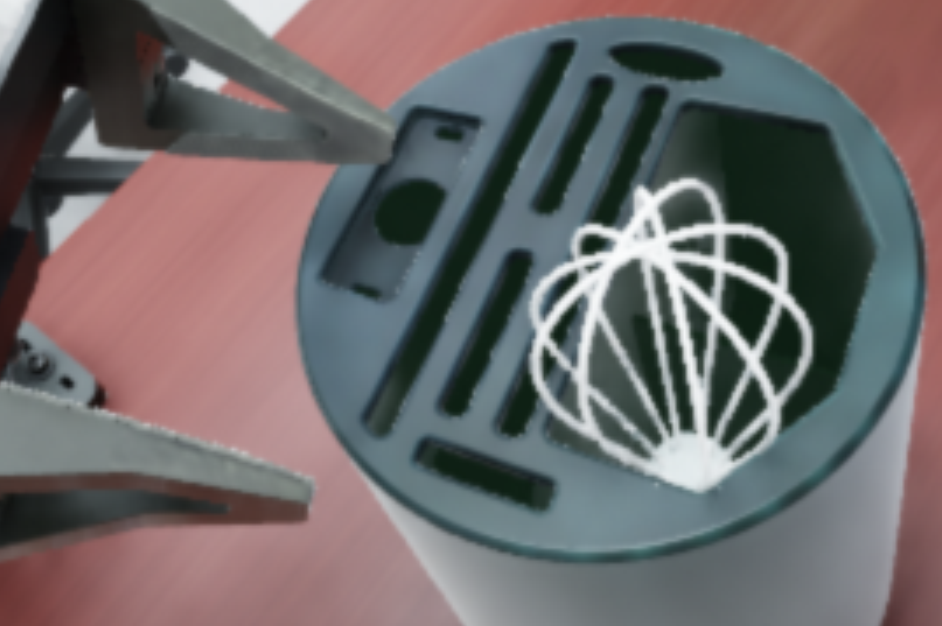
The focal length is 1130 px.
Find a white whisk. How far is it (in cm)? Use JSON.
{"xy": [688, 463], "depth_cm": 28.7}
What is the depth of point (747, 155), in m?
0.336
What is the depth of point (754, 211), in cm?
36.0
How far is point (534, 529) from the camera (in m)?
0.233
